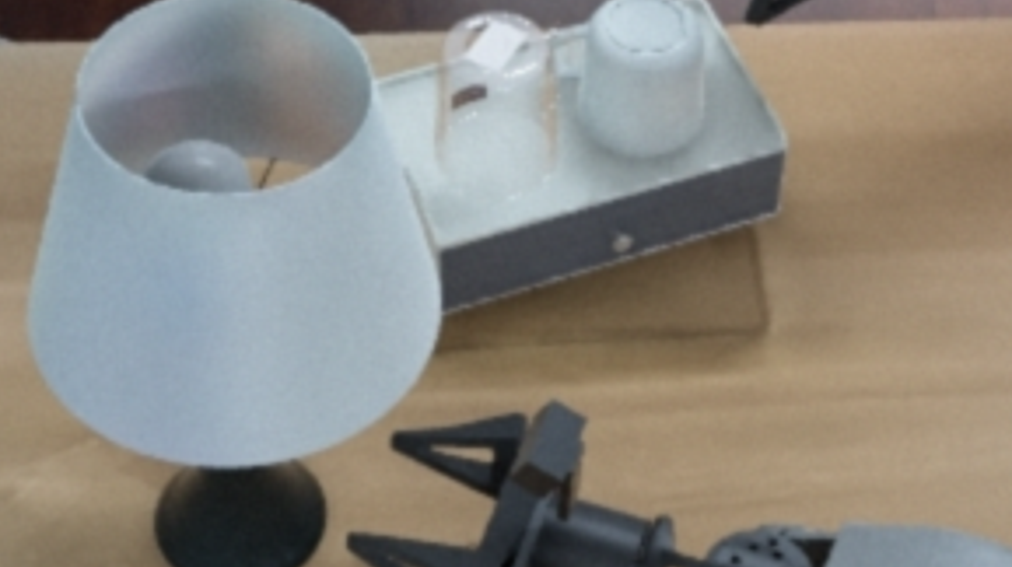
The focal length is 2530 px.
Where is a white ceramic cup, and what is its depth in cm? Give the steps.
Position in the image: (628, 89)
Edges: (581, 75), (703, 75)
Apparent span = 703 - 581 = 122 px
Physical span ≈ 7.5 cm
Distance = focal length × physical span / apparent span = 2530 × 7.5 / 122 = 155.5 cm
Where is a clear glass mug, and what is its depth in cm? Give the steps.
Position in the image: (513, 78)
Edges: (504, 199), (513, 14)
Apparent span = √((513 - 504)² + (199 - 14)²) = 185 px
Physical span ≈ 11.4 cm
Distance = focal length × physical span / apparent span = 2530 × 11.4 / 185 = 155.9 cm
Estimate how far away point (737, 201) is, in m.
1.607
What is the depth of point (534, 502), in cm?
137.0
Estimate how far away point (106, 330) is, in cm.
122.7
